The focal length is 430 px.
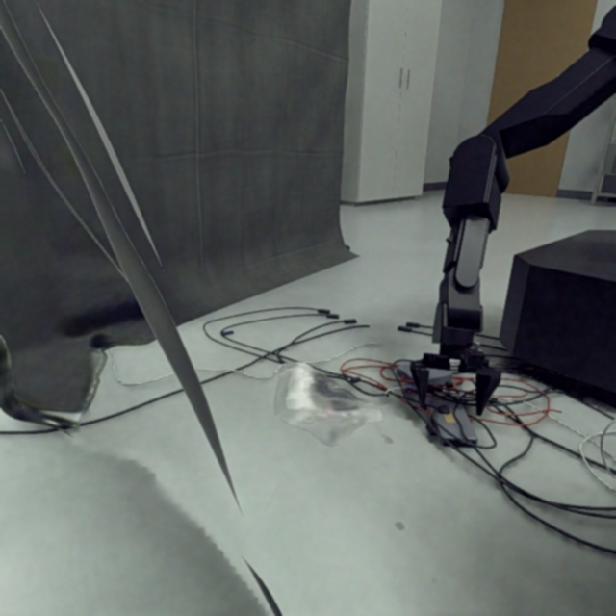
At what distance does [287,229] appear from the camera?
66.35 inches

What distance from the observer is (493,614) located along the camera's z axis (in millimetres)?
467

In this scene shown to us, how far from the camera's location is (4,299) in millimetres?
867

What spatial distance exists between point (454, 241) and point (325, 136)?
3.616ft

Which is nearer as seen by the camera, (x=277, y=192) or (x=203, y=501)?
(x=203, y=501)

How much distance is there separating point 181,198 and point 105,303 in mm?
370

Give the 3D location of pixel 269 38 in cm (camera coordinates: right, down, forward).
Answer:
(-12.0, -85.2, 136.1)

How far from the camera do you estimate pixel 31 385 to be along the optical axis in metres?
0.85

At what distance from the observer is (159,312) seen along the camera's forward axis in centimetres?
46.6

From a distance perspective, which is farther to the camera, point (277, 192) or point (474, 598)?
point (277, 192)

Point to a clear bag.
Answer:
(315,413)

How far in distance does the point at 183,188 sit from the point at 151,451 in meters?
0.81

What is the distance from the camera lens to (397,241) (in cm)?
229.2

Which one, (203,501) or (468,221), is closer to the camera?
(203,501)

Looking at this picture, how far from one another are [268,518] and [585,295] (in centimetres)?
69.5

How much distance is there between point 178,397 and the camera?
858 millimetres

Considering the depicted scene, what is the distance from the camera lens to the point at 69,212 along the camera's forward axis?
100.3 cm

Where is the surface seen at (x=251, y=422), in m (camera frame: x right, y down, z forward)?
(-0.102, 0.207, 0.784)
